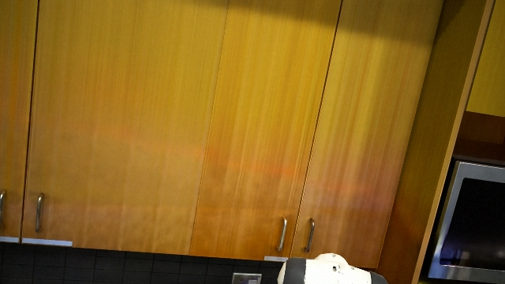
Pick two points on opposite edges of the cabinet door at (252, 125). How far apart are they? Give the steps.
Real size ~ 30.2 cm
Edges: (210, 119), (313, 135)
Size in the image = sqrt((313 - 210)**2 + (135 - 119)**2) = 104 px
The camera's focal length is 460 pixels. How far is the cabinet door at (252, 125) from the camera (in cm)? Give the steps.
Depth = focal length * real size / size in the image = 460 * 30.2 / 104 = 133.6 cm
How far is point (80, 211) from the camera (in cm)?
123.8
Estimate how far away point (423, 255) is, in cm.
126.8
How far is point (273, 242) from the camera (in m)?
1.37
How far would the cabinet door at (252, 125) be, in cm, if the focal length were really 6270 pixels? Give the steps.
Depth = focal length * real size / size in the image = 6270 * 30.2 / 104 = 1820.7 cm
